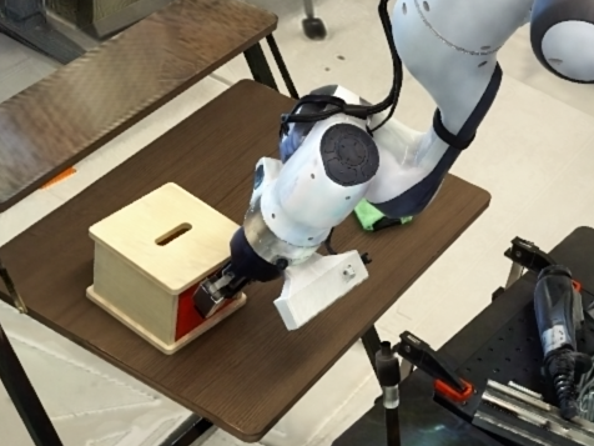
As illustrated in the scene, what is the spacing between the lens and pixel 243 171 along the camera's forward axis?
2013 mm

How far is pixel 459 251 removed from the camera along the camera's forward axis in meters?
3.080

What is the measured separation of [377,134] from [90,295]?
1.494 ft

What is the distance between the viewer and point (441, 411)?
5.317ft

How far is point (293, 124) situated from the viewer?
5.018ft

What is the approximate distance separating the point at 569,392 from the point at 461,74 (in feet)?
1.391

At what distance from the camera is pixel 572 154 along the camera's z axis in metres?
3.448

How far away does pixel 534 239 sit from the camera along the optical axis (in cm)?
315.2

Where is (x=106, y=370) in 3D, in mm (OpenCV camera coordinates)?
(-364, 282, 2645)

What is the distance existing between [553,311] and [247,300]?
390 millimetres

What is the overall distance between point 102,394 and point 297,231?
118.6cm

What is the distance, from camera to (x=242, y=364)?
1703 millimetres

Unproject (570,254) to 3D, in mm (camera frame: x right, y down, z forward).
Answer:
(372, 43, 1888)

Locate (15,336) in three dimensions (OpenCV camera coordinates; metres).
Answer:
(-0.546, 0.220, 2.684)

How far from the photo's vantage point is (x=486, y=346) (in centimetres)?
170.3

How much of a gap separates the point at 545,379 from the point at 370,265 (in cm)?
32.0

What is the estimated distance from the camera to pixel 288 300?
153.5 centimetres
